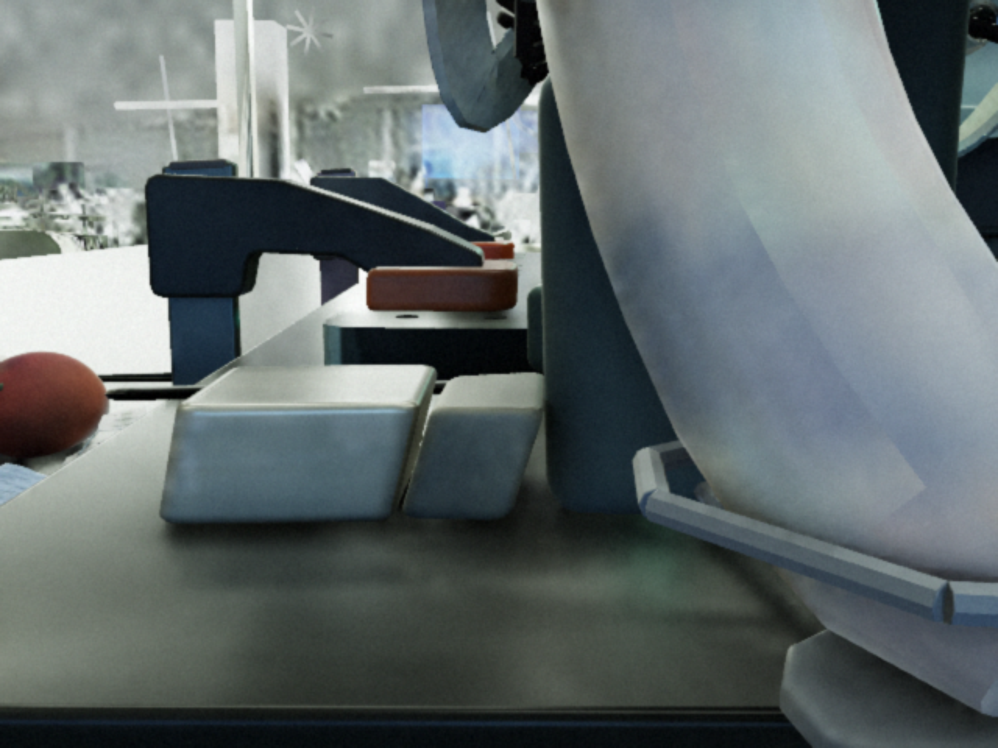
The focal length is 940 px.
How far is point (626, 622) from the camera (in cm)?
10.1
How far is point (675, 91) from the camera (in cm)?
8.3
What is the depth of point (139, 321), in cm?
130.3
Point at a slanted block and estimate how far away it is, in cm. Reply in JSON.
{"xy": [357, 421], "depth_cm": 12.4}
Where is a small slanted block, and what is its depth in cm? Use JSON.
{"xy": [491, 410], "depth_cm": 12.6}
